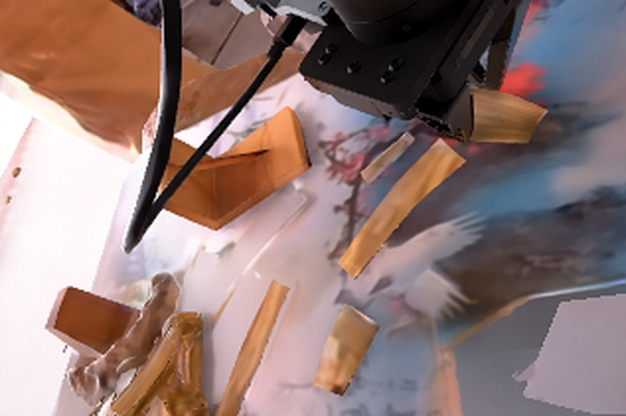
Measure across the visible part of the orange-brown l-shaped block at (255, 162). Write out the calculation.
Physical span ≈ 12.4 cm
Opposite edges: (178, 216), (301, 131)
Span in the image = √((301 - 178)² + (216 - 131)²) = 150 px
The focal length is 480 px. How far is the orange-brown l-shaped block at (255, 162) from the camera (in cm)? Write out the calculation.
Distance = focal length × physical span / span in the image = 480 × 12.4 / 150 = 39.7 cm
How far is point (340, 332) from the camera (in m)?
0.296
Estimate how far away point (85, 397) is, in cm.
44.7
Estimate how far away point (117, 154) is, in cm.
127.9
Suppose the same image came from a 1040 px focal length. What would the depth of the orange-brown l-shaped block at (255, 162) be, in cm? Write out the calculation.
Distance = focal length × physical span / span in the image = 1040 × 12.4 / 150 = 86.0 cm
